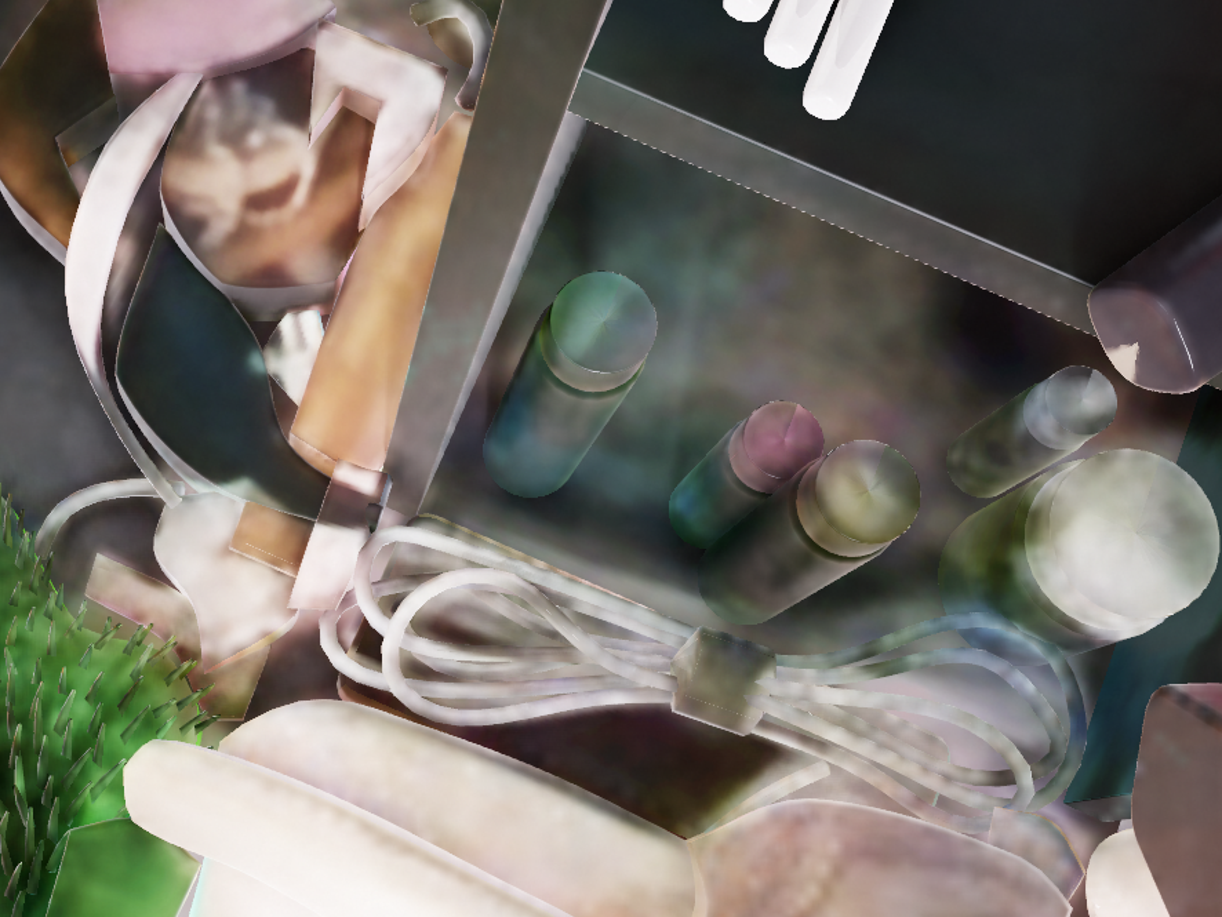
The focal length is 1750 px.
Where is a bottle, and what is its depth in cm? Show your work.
Position in the image: (528, 452)
Opposite edges: (507, 385), (598, 435)
Span in the image = √((598 − 507)² + (435 − 385)²) = 104 px
Real span ≈ 3.3 cm
Depth = focal length × real span ÷ span in the image = 1750 × 3.3 ÷ 104 = 55.5 cm
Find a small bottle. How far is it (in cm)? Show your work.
Position in the image: (1066, 399)
Opposite edges: (1012, 398), (1050, 464)
Span in the image = √((1050 − 1012)² + (464 − 398)²) = 76 px
Real span ≈ 2.5 cm
Depth = focal length × real span ÷ span in the image = 1750 × 2.5 ÷ 76 = 57.6 cm
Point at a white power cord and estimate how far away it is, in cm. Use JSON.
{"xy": [731, 681], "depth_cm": 55.5}
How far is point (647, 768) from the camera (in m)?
0.573
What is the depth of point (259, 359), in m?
0.597
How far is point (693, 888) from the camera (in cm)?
53.0
